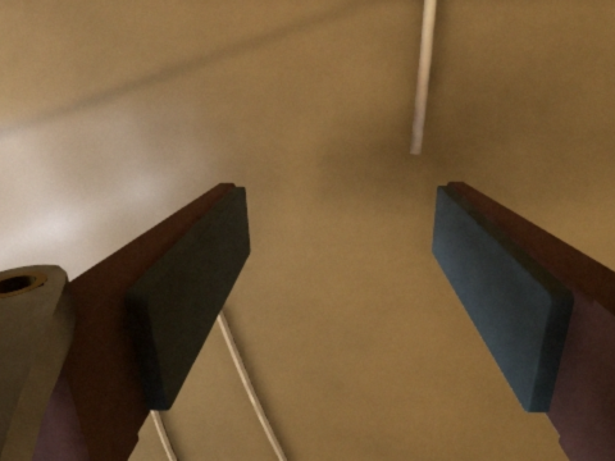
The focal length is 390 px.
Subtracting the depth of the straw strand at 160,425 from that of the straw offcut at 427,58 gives -7 cm.
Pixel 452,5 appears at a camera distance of 11 cm.
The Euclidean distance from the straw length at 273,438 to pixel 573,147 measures 16 cm.
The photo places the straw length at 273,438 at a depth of 17 cm.
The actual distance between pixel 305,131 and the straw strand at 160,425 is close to 15 cm.
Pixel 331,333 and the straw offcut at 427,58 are 10 cm apart.
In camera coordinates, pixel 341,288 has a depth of 15 cm.
